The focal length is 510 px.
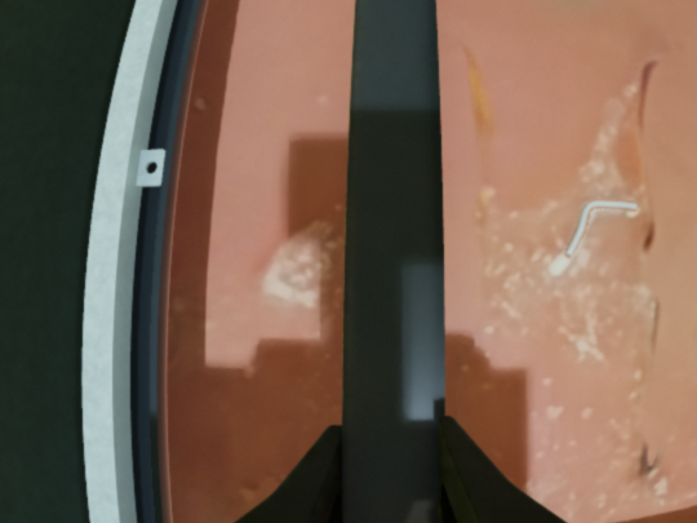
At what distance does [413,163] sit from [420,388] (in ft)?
0.160

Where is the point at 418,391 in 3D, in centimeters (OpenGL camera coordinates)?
(1.4, -2.7, -10.2)

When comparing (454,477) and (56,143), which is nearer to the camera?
(454,477)

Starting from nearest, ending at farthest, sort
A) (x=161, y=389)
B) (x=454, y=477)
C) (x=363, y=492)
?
(x=454, y=477), (x=363, y=492), (x=161, y=389)

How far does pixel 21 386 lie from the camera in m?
0.115

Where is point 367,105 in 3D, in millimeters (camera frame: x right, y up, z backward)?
(4, 36, -114)

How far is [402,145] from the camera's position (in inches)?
4.38

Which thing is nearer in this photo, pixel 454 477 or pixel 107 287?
pixel 454 477

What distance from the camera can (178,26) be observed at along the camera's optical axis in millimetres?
141

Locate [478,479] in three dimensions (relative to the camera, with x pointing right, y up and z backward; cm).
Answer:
(1.9, -3.4, -7.1)

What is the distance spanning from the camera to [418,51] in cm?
11.5

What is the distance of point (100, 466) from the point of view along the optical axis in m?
0.110

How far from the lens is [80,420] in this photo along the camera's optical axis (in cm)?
11.2

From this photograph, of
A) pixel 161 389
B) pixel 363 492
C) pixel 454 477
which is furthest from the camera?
pixel 161 389

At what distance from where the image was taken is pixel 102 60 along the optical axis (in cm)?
12.6

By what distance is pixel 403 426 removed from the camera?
0.101 metres

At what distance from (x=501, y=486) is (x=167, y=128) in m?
0.120

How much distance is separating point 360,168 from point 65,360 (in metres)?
0.089

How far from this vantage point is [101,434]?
11.1 cm

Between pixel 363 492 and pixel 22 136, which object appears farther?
pixel 22 136

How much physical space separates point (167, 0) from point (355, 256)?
97 millimetres

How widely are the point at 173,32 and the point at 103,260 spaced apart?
0.076 meters

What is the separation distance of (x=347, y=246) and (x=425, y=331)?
24 mm
